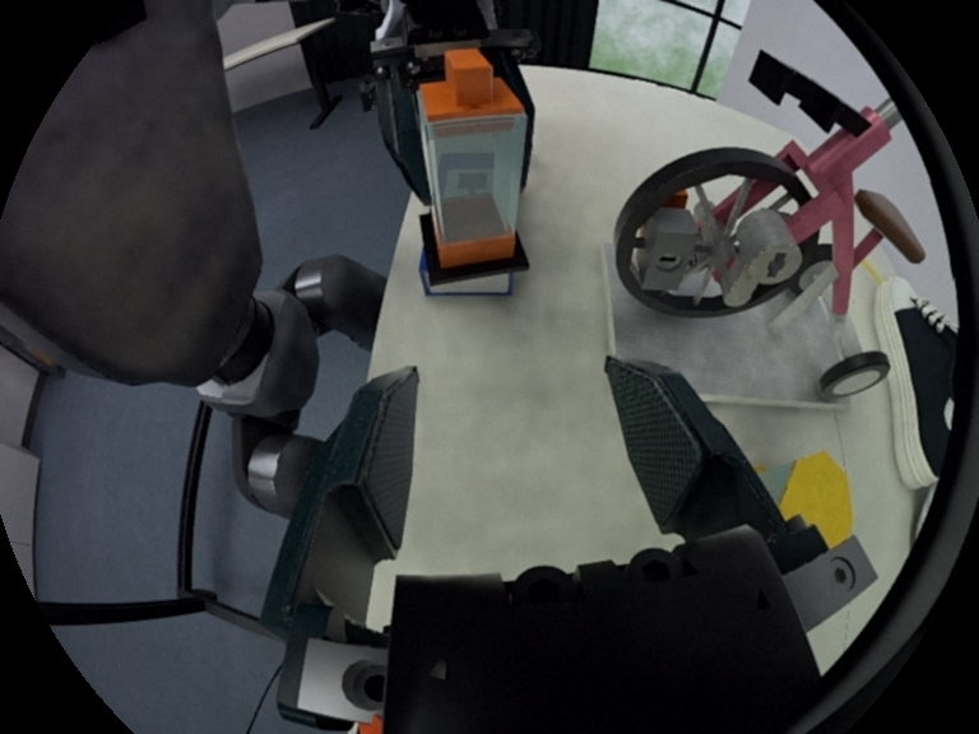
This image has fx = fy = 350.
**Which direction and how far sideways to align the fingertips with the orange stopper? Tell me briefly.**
Roughly 0.8 inches left for the orange stopper.

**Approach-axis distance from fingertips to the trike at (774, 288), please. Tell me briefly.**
It's 3.1 inches.

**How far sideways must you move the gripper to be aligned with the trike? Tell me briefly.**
It's 7.3 inches right.

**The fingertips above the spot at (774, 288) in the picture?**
No.

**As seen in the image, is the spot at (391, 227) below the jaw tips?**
No.

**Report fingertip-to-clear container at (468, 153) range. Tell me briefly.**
2.9 inches.

